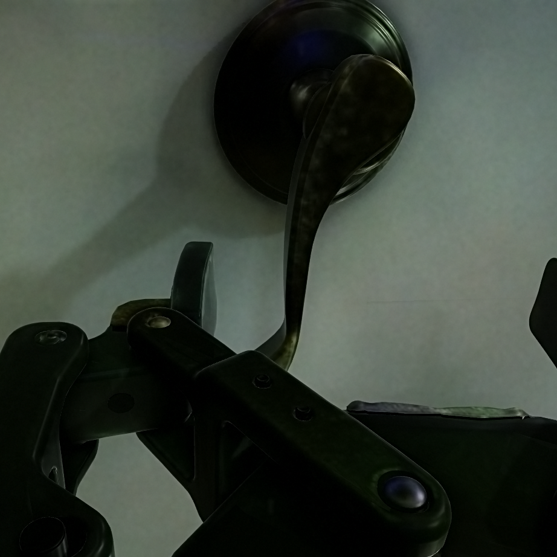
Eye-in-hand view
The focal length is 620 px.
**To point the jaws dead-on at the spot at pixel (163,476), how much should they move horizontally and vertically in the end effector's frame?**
left: 71 millimetres and down: 124 millimetres

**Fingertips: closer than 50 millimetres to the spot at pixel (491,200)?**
no

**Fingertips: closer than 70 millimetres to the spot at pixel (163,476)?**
no

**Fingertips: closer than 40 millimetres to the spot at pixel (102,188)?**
no

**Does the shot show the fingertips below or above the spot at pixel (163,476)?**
above

